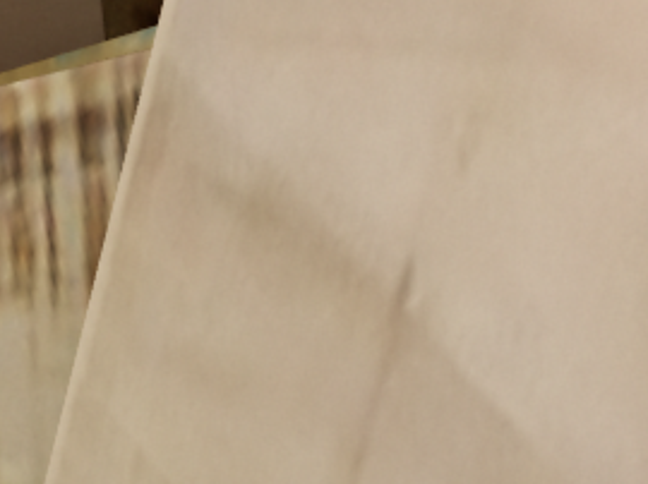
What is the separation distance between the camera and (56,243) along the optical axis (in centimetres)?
36.3

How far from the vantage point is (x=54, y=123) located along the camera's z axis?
36.3 centimetres

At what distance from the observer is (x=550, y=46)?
9.31 inches

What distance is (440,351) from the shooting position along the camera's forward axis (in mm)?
253

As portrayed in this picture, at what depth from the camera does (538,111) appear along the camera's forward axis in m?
0.238

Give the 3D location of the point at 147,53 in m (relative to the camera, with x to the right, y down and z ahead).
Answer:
(-0.034, -0.037, 0.338)

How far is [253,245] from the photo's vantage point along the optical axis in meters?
0.286

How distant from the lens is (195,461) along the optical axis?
29.9 cm

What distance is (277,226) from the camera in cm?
28.1

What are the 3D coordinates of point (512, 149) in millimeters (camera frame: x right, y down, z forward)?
(27, -13, 242)

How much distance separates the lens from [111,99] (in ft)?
1.139

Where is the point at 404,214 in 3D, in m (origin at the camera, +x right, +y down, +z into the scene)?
(0.012, -0.004, 0.259)
